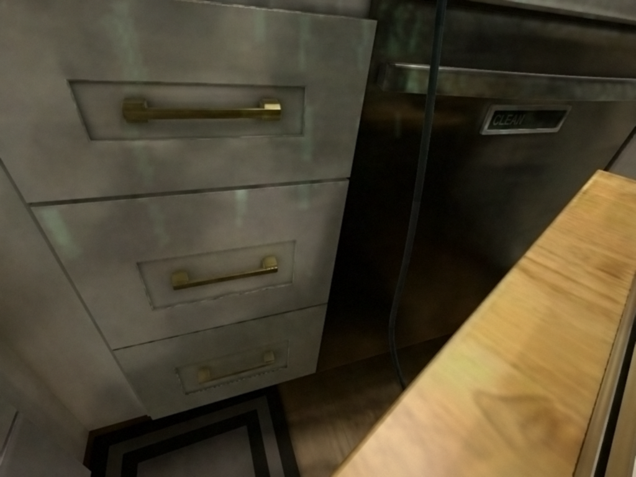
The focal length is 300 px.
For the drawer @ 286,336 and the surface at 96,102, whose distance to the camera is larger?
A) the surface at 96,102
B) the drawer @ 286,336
B
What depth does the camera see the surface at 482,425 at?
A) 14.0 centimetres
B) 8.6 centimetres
A
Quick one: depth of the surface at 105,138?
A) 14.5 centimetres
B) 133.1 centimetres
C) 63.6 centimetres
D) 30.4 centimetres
D
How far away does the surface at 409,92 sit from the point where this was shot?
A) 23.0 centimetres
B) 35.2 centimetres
B
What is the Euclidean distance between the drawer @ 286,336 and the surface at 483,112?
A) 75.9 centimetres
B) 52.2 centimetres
B
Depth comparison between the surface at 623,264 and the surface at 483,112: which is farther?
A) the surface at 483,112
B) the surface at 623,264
A
